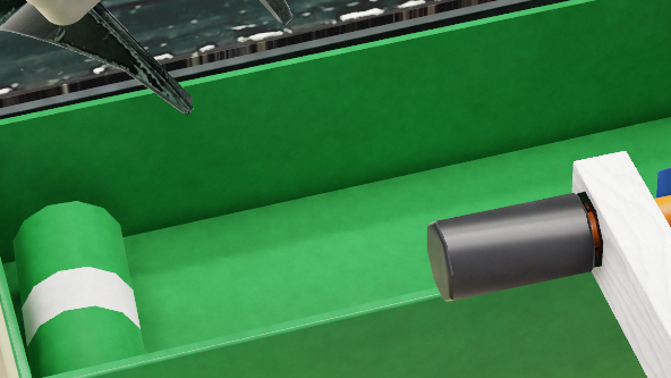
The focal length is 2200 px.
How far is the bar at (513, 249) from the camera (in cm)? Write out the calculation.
Real size ≈ 2.0 cm
Edges: (505, 206), (521, 285)
Apparent size = √((521 − 505)² + (285 − 206)²) = 81 px
Distance from the camera = focal length × real size ÷ apparent size = 2200 × 2.0 ÷ 81 = 54.3 cm
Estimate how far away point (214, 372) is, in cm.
71.0
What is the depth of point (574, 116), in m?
0.87
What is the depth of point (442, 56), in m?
0.83
